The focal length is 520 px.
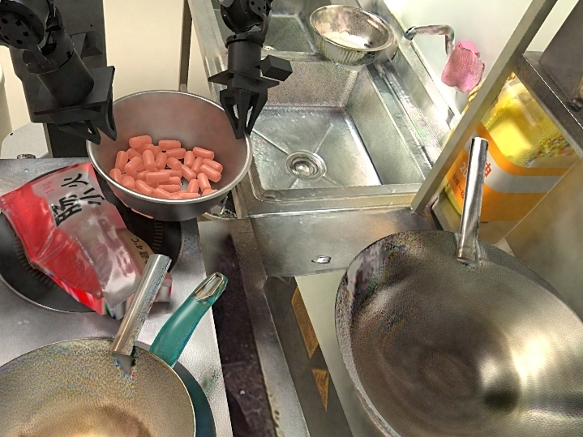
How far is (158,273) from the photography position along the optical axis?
0.621 m

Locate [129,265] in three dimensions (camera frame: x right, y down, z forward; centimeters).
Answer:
(-23.2, 6.7, 73.0)

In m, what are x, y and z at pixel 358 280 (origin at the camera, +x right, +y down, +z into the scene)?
(0.098, 0.091, 0.771)

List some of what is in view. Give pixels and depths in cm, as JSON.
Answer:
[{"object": "large metal cooking vessel", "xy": [491, 355], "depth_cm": 82.8}, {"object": "red plastic sausage bag", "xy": [61, 216], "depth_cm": 76.3}, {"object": "steel colander", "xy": [347, 40], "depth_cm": 166.3}, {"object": "metal wok", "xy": [50, 433], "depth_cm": 56.2}]

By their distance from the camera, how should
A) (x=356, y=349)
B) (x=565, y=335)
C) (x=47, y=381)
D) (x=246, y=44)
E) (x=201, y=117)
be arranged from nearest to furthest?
(x=47, y=381), (x=356, y=349), (x=565, y=335), (x=246, y=44), (x=201, y=117)

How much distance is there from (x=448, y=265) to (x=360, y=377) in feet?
0.927

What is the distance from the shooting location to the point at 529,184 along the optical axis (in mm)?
1030

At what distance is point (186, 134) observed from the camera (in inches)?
37.49

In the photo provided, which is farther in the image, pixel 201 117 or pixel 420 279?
pixel 201 117

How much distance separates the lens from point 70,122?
683mm

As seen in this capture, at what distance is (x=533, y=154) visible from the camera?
0.964 m

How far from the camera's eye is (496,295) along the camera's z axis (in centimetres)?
85.5

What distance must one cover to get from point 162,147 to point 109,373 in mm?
461

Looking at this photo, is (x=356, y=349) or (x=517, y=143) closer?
(x=356, y=349)

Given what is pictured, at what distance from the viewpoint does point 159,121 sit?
36.69 inches

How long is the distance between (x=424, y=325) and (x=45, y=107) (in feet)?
2.127

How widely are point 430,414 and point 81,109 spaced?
0.635 m

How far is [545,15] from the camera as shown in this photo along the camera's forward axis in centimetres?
85.8
